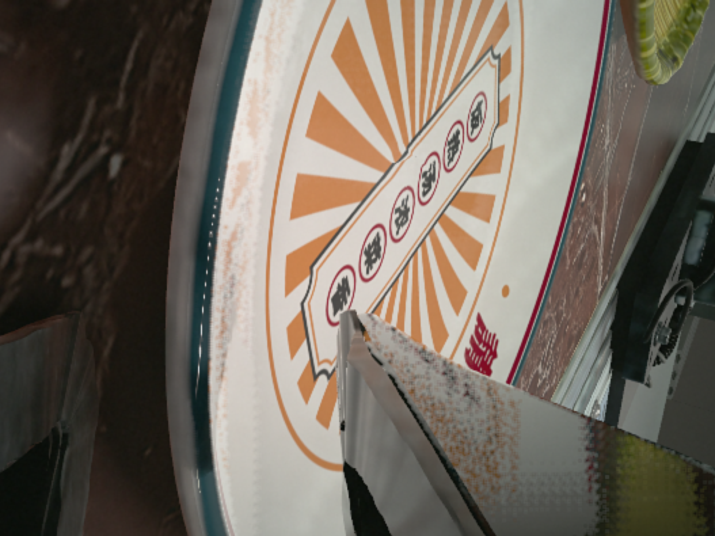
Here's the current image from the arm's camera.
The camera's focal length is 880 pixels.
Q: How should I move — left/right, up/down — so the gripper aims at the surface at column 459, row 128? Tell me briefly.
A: Just 4.3 cm right and 0.6 cm up.
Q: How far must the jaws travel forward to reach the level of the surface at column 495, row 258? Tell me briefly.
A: Something like 10.8 cm.
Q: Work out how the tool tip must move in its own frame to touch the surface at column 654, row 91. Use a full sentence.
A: Move the gripper 18.5 cm right, 5.1 cm down and 34.3 cm forward.
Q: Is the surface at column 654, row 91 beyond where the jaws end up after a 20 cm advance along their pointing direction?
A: Yes.
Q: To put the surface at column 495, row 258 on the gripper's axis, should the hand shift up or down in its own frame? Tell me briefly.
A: Move the gripper down.
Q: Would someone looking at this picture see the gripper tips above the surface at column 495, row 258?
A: No.
